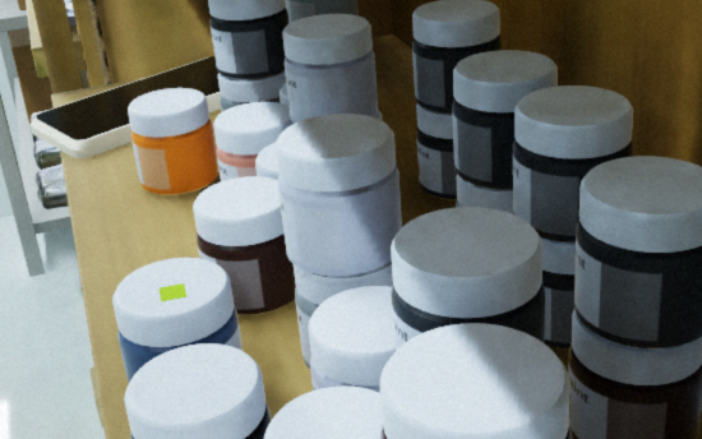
**Question:** Looking at this photo, is the spot at (513, 100) or the spot at (443, 260) farther from where the picture was taken? Tell me briefly.
**Answer:** Looks like the spot at (513, 100).

**Question:** Next, the distance between the spot at (476, 304) and the paint jar at (645, 291). In centimetres, please. Tell me briefly.
**Answer:** I get 6.8 cm.

**Question:** Find the real distance, not the image one, between the spot at (590, 253) and the spot at (170, 379). In centimetres, please. Tell me briefly.
**Answer:** Straight line: 14.8 cm.

**Question:** In three-dimensional space, how far apart are the spot at (439, 245) and the spot at (513, 100) in centimetres? Tell me briefly.
**Answer:** Estimated: 14.2 cm.

